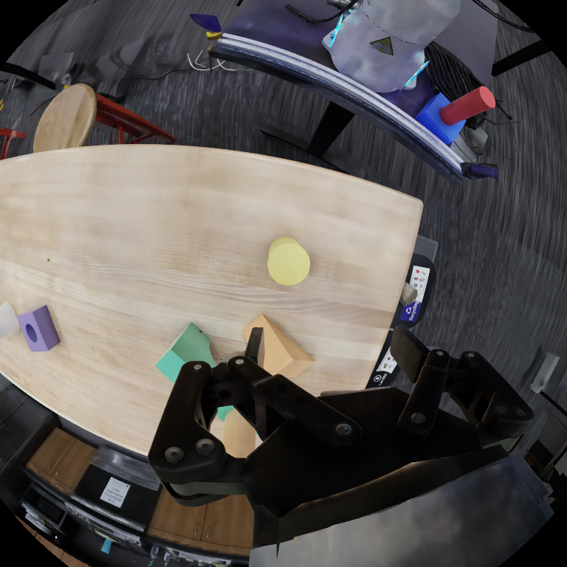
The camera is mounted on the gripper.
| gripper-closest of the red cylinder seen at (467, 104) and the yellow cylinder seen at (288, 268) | The yellow cylinder |
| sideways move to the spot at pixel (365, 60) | Right by 9 cm |
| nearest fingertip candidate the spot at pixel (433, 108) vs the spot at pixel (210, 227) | The spot at pixel (210, 227) |
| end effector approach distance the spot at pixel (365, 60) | 18 cm |
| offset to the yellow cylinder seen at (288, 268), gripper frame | Left by 3 cm; up by 3 cm; forward by 6 cm |
